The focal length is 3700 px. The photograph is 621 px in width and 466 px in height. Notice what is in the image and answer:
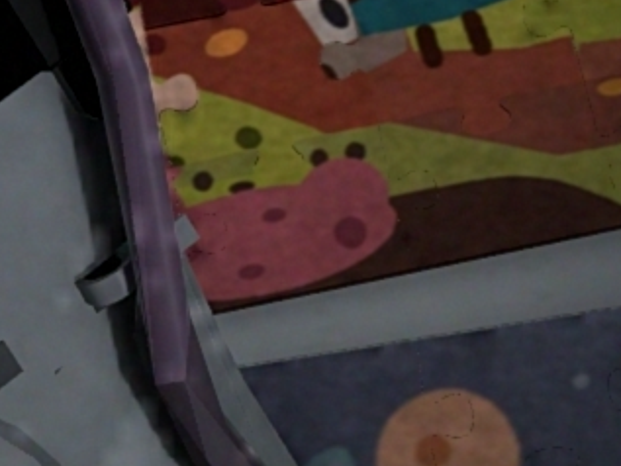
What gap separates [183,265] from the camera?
521 mm

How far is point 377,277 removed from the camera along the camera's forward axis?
0.882 metres

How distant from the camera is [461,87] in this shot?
0.914 meters

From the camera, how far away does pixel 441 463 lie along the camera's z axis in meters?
0.847

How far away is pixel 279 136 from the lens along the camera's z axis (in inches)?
35.86

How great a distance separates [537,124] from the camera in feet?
2.965

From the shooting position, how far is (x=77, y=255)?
0.510 m

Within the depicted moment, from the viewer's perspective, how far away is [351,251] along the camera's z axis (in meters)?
0.886

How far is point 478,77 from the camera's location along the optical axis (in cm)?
91.5
